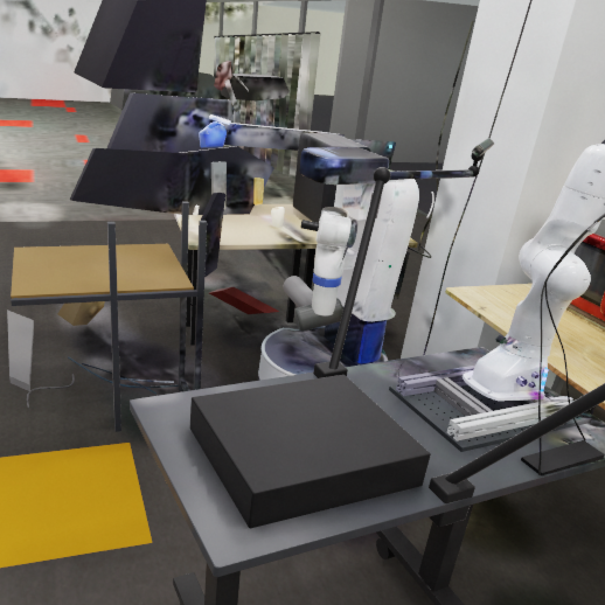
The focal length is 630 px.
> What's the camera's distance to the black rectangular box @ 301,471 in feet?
Approx. 4.0 feet.
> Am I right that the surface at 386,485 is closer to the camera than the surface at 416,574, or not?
Yep.
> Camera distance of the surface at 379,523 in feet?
Approx. 4.1 feet.
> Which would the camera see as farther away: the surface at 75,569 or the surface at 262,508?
The surface at 75,569.
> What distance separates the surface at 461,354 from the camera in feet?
Approx. 6.7 feet.
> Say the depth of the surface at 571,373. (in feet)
Approx. 6.3 feet.
